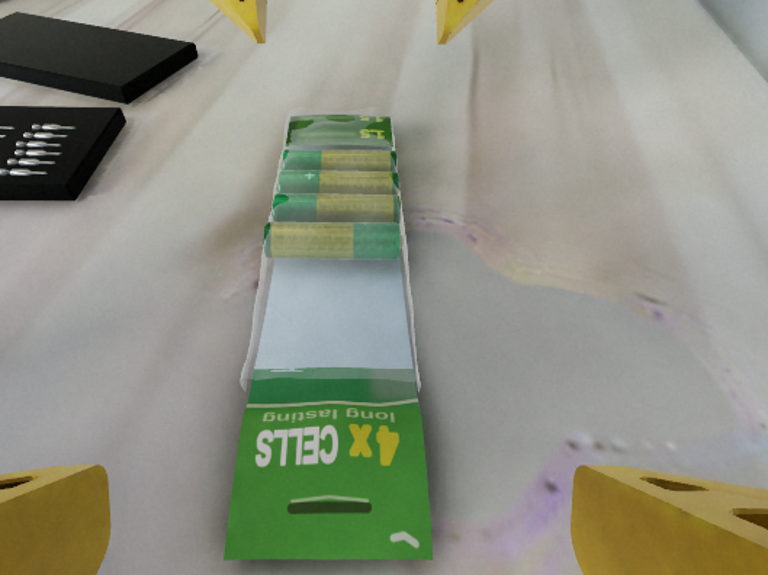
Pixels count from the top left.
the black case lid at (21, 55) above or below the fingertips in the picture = above
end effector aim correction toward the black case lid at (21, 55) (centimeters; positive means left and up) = 19.3, 12.2
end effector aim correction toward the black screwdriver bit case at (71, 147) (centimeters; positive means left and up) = 12.5, 6.4
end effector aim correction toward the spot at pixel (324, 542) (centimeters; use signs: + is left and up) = 0.4, -3.3
